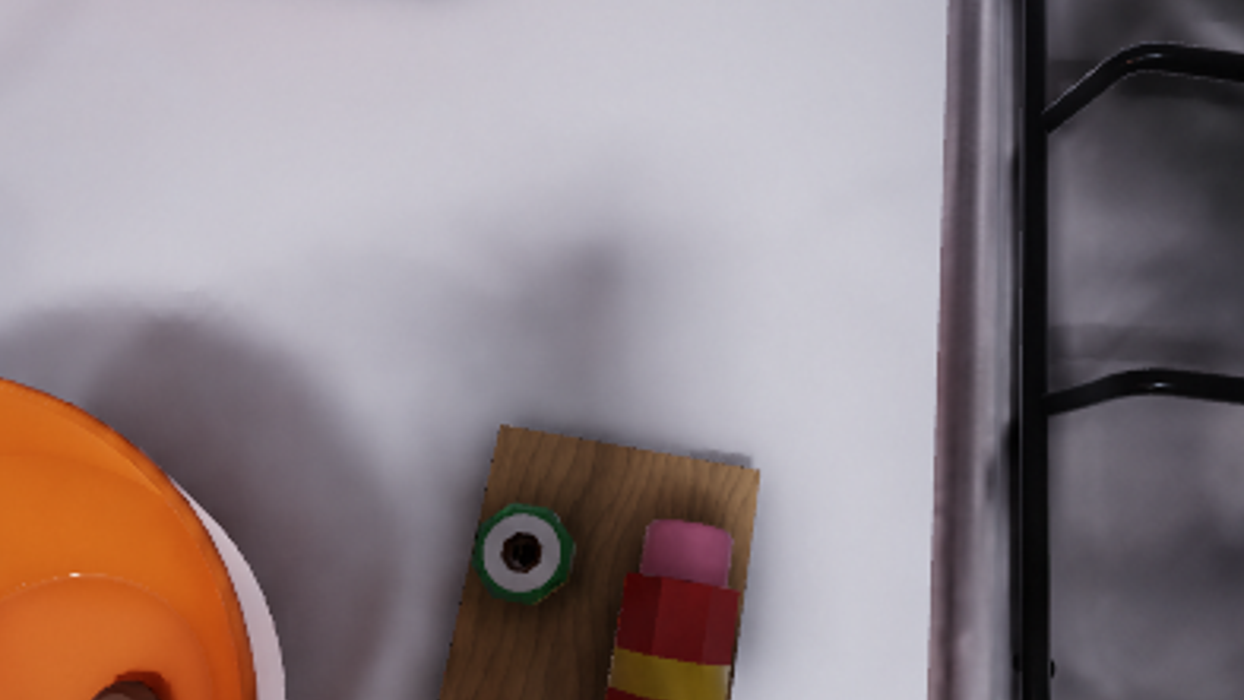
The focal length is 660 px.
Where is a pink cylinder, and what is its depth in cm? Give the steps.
Position in the image: (704, 546)
Edges: (645, 544), (731, 557)
Span in the image = √((731 - 645)² + (557 - 544)²) = 87 px
True span ≈ 2.1 cm
Distance from the camera = focal length × true span / span in the image = 660 × 2.1 / 87 = 15.9 cm
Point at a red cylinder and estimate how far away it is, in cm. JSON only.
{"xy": [669, 654], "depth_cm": 15.0}
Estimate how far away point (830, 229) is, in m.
0.215
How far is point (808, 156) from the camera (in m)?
0.221
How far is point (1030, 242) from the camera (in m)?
0.205
